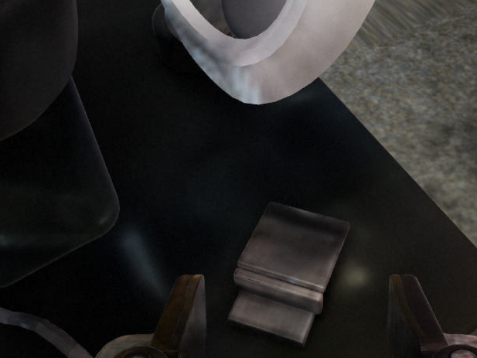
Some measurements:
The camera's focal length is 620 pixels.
[request] aim check on pixel (353, 175), tolerance 11 millimeters
[a] Yes [b] No
[reply] b
[request] Is the fingertip distance to pixel (166, 283) shorter than 51 millimeters?
[a] No [b] Yes
[reply] a
[request] How far does the hand need to go straight ahead to be even with the metal bracket at pixel (287, 252)?
[a] 17 millimeters [b] 47 millimeters [c] 29 millimeters [d] 78 millimeters
[reply] b
